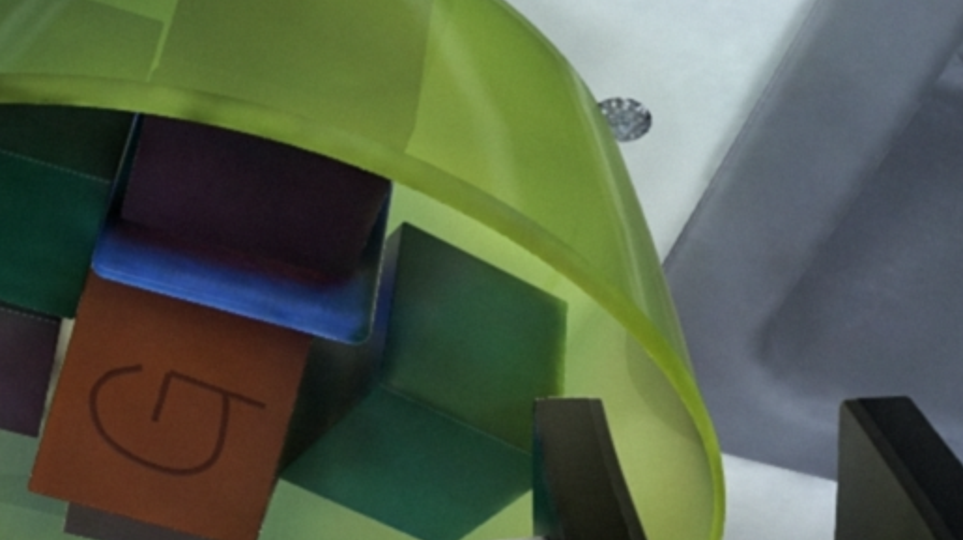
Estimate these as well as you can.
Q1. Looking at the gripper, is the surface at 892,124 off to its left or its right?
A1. Right.

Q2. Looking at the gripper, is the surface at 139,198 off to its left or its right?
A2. Left.

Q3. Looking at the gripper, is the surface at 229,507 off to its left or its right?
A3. Left.

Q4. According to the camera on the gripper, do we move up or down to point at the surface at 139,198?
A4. Up.

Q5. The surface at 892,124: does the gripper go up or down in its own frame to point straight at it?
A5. Up.

